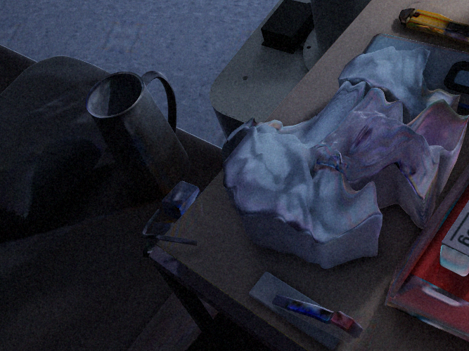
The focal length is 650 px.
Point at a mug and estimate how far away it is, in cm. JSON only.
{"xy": [153, 171], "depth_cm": 104.3}
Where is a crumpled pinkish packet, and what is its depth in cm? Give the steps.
Position in the image: (395, 168)
Edges: (341, 120), (450, 172)
Size in pixels = sqrt((450 - 341)**2 + (172 - 120)**2) = 121 px
Actual size ~ 12.1 cm
Distance from the camera = focal length * actual size / size in pixels = 650 * 12.1 / 121 = 65.0 cm
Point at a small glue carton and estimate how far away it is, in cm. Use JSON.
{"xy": [458, 258], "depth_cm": 59.2}
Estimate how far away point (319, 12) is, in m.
1.251
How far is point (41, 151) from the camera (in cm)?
108.1
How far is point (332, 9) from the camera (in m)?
1.216
